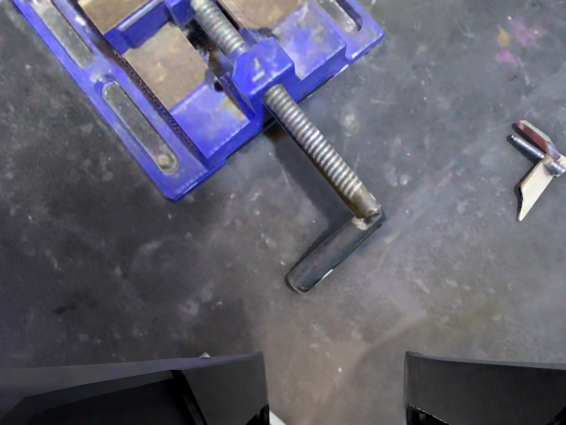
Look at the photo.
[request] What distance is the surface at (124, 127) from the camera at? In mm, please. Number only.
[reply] 258
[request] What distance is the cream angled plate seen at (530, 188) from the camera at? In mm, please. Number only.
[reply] 240
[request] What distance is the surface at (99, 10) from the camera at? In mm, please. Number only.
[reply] 219
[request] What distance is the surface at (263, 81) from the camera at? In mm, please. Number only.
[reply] 210
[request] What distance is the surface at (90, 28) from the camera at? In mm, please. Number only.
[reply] 266
